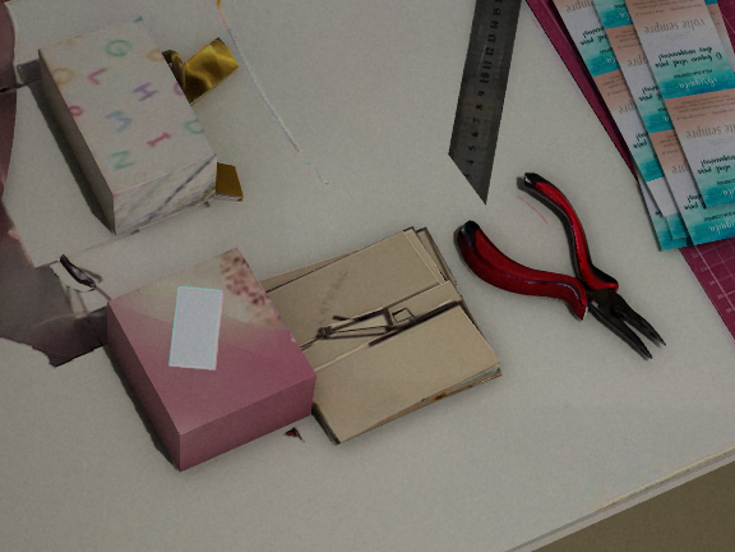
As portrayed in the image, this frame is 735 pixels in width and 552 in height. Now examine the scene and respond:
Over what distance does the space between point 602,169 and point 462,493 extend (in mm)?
232

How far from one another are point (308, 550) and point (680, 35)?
1.336 ft

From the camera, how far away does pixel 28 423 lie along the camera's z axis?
121.2 cm

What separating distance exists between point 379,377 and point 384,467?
50 mm

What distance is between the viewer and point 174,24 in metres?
1.35

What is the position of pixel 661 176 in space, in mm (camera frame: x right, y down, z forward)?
(176, -59, 1302)

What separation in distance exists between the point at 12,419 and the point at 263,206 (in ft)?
0.65

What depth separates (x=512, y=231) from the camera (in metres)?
1.29

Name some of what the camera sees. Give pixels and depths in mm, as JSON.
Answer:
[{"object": "steel ruler", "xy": [488, 51], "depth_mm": 1349}, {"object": "pink gift box", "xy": [281, 391], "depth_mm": 1177}, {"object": "lettered gift box", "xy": [119, 138], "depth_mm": 1245}, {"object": "white paper rectangle", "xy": [198, 345], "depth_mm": 1186}]

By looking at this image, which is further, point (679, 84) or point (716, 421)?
point (679, 84)

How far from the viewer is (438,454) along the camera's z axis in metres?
1.22

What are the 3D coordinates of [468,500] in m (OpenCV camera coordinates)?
(0.056, 0.124, 1.206)

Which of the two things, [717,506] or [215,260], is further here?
[717,506]

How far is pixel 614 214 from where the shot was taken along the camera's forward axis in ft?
4.27

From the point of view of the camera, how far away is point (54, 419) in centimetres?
121.4

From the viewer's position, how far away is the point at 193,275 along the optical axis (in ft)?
3.96

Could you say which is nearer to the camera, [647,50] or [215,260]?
[215,260]

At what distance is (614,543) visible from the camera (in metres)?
2.02
